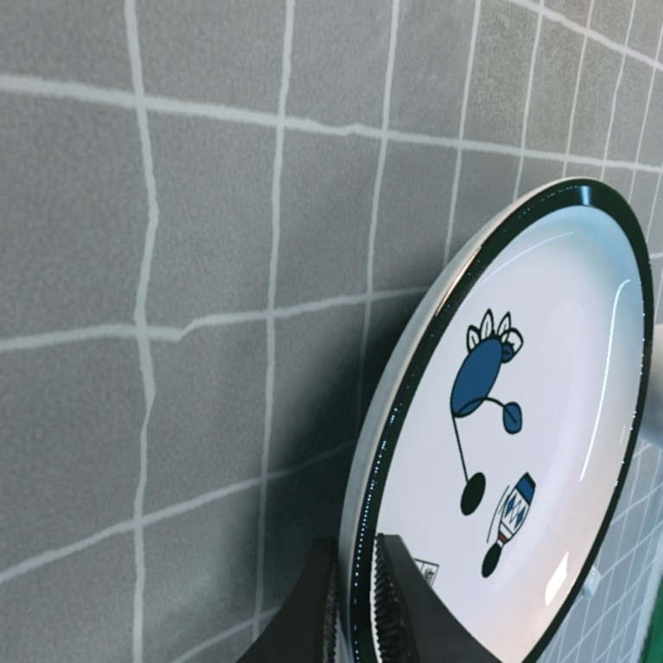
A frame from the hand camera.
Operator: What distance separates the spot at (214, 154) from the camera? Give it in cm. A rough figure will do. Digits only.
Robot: 14
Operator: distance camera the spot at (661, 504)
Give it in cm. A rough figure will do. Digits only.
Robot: 51
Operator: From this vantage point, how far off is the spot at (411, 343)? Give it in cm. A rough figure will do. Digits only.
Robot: 14
